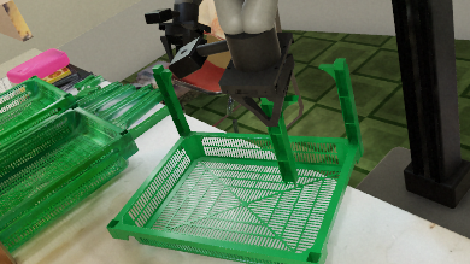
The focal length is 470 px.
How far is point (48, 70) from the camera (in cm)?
144.0
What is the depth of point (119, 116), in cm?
117.9
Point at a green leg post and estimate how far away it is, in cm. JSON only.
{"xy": [288, 158], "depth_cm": 63.7}
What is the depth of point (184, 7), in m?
1.020
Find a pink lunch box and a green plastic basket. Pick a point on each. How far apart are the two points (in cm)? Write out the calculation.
Pink lunch box: at (46, 62), depth: about 144.6 cm
Green plastic basket: at (176, 240), depth: about 72.0 cm
Gap in the image plane: about 63.2 cm
Depth gap = 144.6 - 72.0 = 72.6 cm
Straight-line distance = sqrt(gap in the image plane^2 + depth gap^2) = sqrt(63.2^2 + 72.6^2) = 96.3 cm
